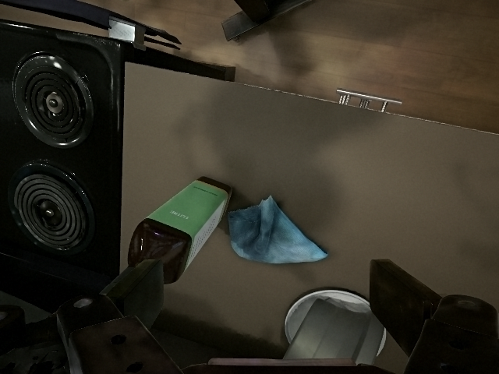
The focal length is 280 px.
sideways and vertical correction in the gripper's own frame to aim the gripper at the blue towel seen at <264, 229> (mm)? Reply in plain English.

The sideways and vertical offset from the gripper's axis to the blue towel seen at <264, 229> is 23mm right and 78mm down.

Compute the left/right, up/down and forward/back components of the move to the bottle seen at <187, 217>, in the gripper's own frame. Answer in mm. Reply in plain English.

The fingertips will meet the bottle seen at <187, 217> after a gripper-frame move of 94mm left, 28mm down and 270mm forward.

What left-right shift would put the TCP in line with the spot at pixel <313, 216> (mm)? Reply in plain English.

To be in line with the spot at pixel <313, 216>, the fingertips should slide 118mm right.

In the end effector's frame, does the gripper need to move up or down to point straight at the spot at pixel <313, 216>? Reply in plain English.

To aim directly at the spot at pixel <313, 216>, the end effector must shift, in its own frame, down.

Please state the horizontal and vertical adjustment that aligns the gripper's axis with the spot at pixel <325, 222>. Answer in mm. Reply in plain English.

In the tool frame, pointing the fingers straight at the spot at pixel <325, 222> calls for a shift of 140mm right and 64mm down.

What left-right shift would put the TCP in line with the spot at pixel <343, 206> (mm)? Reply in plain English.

To be in line with the spot at pixel <343, 206>, the fingertips should slide 169mm right.

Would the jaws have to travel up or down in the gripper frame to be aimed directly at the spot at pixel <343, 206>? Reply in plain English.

In the gripper's own frame, the vertical direction toward the spot at pixel <343, 206> is down.

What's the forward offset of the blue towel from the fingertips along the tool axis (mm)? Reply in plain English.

Along the gripper's pointing direction, the blue towel lies ahead of the fingertips by 412mm.

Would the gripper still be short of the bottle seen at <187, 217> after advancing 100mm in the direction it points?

yes

